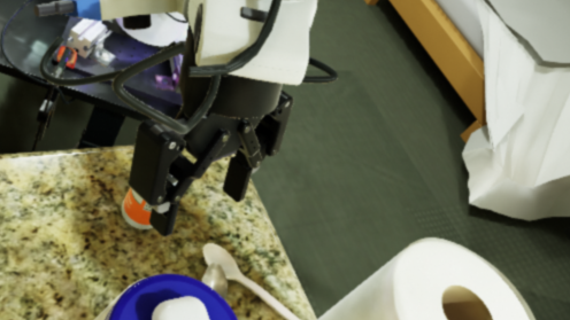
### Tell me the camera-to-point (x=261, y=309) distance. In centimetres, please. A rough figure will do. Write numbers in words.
Seventy-four centimetres.

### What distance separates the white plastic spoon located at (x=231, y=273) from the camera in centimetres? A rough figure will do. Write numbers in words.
Seventy-four centimetres.

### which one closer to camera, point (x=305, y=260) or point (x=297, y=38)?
Point (x=297, y=38).

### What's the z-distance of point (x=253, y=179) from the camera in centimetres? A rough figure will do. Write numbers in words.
Two hundred twenty-two centimetres.

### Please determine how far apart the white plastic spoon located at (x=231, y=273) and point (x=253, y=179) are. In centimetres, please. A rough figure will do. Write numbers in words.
One hundred forty-eight centimetres.

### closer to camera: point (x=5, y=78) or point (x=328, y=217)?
Point (x=5, y=78).

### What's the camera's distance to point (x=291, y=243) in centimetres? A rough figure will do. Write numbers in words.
Two hundred twelve centimetres.

